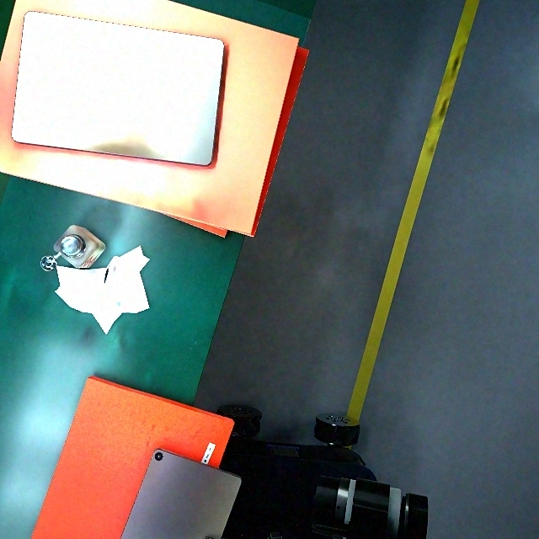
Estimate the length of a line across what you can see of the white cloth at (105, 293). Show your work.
Physical size ~ 13.8 cm
Edge pixels: (66, 303), (143, 285)
Apparent size = sqrt((143 - 66)**2 + (303 - 285)**2) = 79 px
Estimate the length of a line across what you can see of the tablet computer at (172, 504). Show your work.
Physical size ~ 16.5 cm
Edge pixels: (138, 492), (226, 523)
Apparent size = sqrt((226 - 138)**2 + (523 - 492)**2) = 93 px
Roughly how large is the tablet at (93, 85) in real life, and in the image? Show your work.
Physical size ~ 25.2 cm
Edge pixels: (17, 76), (218, 101)
Apparent size = sqrt((218 - 17)**2 + (101 - 76)**2) = 203 px
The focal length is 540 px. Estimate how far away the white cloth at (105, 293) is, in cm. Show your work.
Distance = focal length * physical size / apparent size = 540 * 13.8 / 79 = 94.3 cm
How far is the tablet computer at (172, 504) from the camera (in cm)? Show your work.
Distance = focal length * physical size / apparent size = 540 * 16.5 / 93 = 95.8 cm
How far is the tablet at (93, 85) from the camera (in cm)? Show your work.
Distance = focal length * physical size / apparent size = 540 * 25.2 / 203 = 67.0 cm
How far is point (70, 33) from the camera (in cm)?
68.6
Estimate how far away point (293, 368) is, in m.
1.779
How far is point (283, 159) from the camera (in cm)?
177.0
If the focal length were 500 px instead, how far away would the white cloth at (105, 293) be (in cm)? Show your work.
Distance = focal length * physical size / apparent size = 500 * 13.8 / 79 = 87.3 cm
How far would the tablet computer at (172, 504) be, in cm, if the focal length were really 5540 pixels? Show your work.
Distance = focal length * physical size / apparent size = 5540 * 16.5 / 93 = 982.9 cm
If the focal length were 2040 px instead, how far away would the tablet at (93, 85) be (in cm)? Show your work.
Distance = focal length * physical size / apparent size = 2040 * 25.2 / 203 = 253.2 cm
